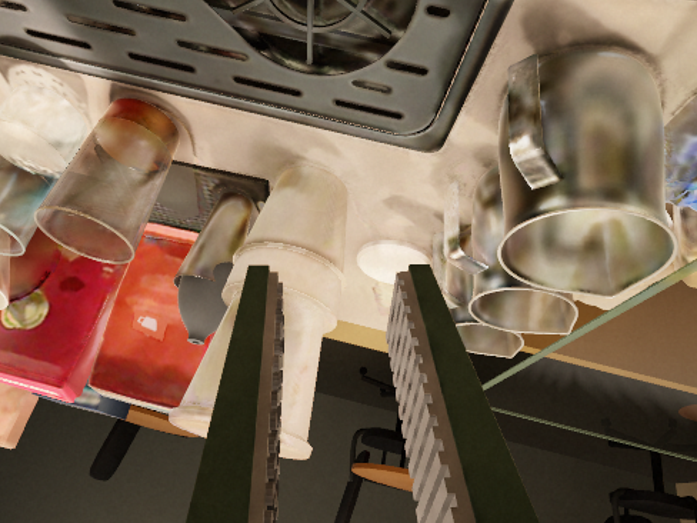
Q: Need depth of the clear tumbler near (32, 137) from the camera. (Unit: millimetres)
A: Its depth is about 315 mm.
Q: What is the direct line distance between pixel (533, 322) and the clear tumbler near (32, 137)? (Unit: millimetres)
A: Just about 364 mm.
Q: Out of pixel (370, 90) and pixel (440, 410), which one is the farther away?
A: Pixel (370, 90) lies farther out.
